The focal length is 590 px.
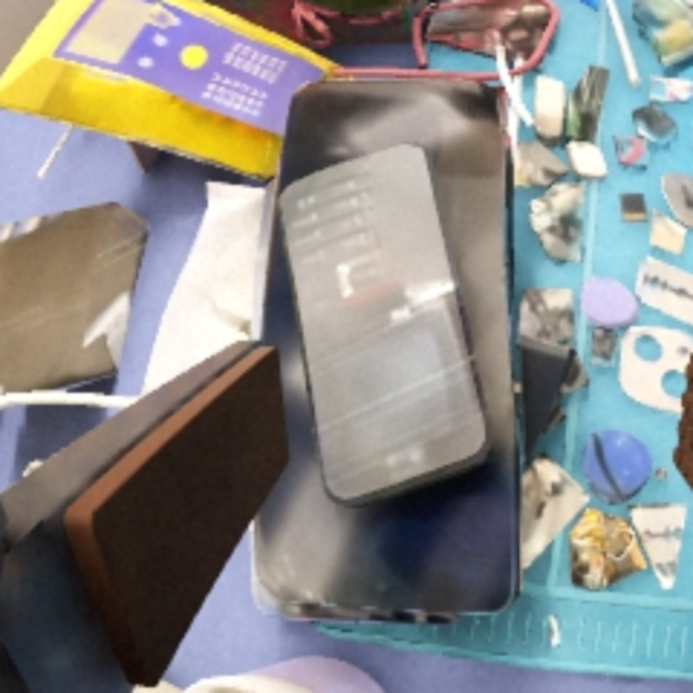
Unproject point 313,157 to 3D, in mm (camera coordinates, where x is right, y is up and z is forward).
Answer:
(-14, 67, 203)

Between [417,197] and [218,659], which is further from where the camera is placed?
[218,659]

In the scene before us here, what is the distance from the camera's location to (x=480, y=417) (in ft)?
0.484

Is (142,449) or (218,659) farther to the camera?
(218,659)

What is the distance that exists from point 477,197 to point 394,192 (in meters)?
0.029

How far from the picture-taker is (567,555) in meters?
0.195

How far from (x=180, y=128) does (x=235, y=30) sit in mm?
54

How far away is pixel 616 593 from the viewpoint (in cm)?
18.5

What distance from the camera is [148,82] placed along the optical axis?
22.4cm

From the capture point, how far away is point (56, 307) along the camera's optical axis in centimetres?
23.0

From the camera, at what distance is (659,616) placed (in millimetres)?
180

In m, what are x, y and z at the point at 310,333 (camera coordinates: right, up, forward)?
(-0.010, 0.004, 0.161)

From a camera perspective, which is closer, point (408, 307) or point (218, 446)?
point (218, 446)

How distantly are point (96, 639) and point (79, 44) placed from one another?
236mm

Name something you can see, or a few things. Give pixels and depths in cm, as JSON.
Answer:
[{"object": "dark grey phone", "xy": [365, 301], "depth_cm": 16.3}, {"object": "yellow multimeter", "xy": [189, 67], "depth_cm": 23.1}, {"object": "gold-brown polygonal chunk", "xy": [590, 550], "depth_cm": 19.0}]

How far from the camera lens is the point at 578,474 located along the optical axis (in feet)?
0.667

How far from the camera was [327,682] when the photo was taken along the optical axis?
0.559 feet

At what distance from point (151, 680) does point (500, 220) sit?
165mm
